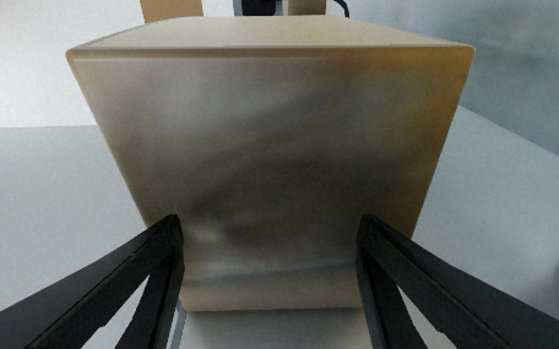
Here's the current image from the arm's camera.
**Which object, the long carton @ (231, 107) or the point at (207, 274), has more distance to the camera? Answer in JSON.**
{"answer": "point at (207, 274)"}

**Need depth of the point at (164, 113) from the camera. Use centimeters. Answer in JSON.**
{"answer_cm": 8}

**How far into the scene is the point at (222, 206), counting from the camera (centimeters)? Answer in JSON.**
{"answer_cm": 11}

